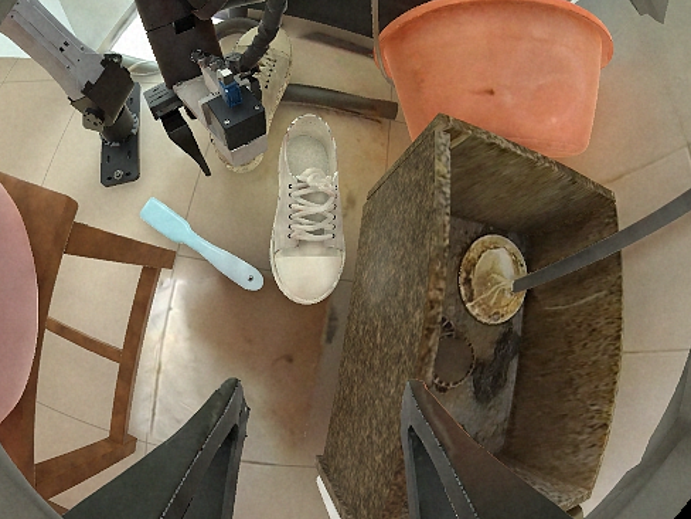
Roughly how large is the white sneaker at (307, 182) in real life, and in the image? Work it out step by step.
Physical size ≈ 25.9 cm
Opposite edges: (307, 115), (307, 303)
Size in pixels = 303 - 115 = 188 px
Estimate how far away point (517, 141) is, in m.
0.315
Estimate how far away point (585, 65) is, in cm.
26.6
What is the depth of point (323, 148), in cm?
49.0
